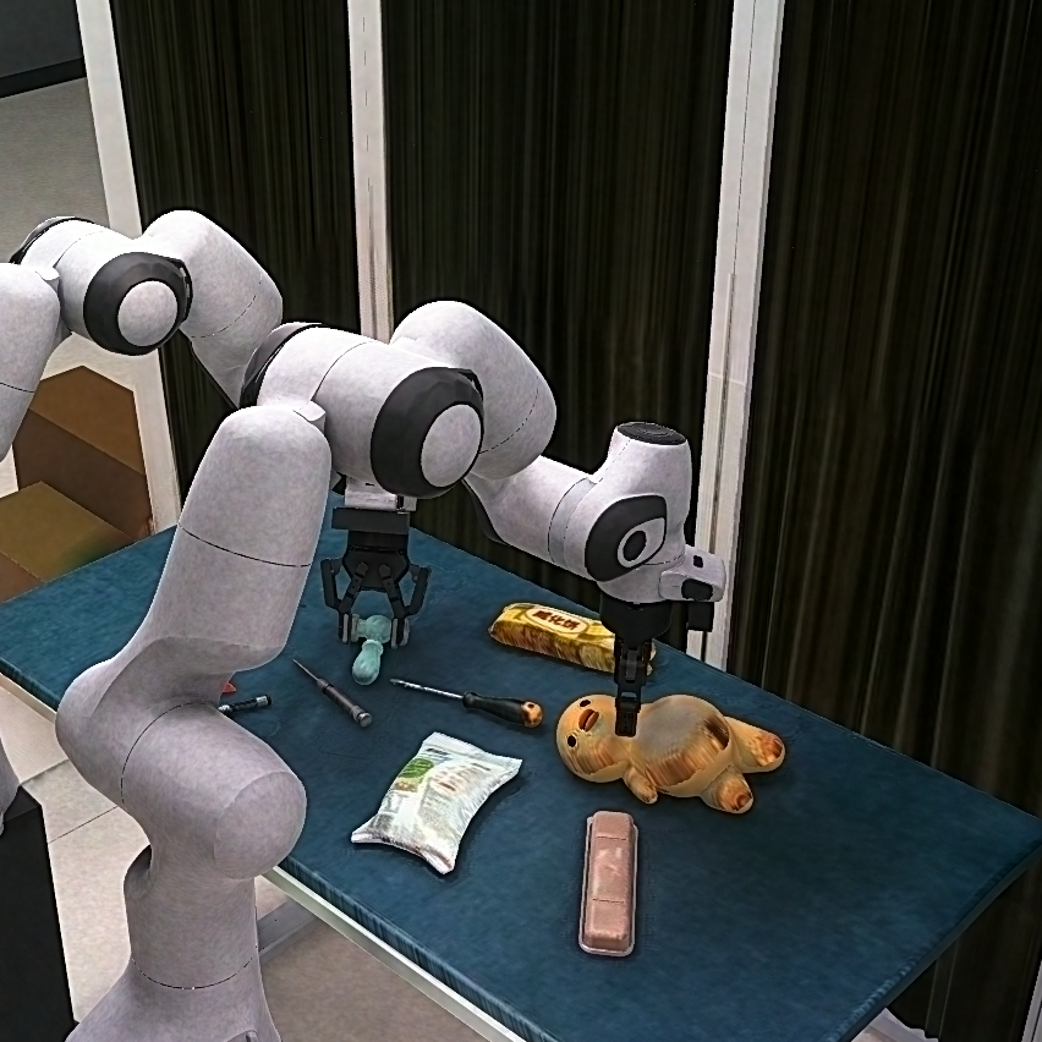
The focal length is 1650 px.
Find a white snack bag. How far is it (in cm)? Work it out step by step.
Location: (449, 804)
Endpoints: (398, 775), (469, 822)
Size in the image = sqrt((469 - 398)^2 + (822 - 775)^2) = 85 px
True size: about 9.3 cm
Depth = focal length * true size / size in the image = 1650 * 9.3 / 85 = 180.5 cm
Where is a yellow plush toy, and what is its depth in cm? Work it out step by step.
Location: (708, 740)
Endpoints: (556, 736), (781, 762)
Size in the image = sqrt((781 - 556)^2 + (762 - 736)^2) = 226 px
True size: about 24.6 cm
Depth = focal length * true size / size in the image = 1650 * 24.6 / 226 = 179.6 cm
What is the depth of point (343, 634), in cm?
205.1
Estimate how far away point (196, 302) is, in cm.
172.0
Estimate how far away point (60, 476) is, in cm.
335.2
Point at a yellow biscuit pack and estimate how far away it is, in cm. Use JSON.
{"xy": [571, 645], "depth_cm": 202.1}
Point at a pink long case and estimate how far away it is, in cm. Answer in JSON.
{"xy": [614, 936], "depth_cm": 159.6}
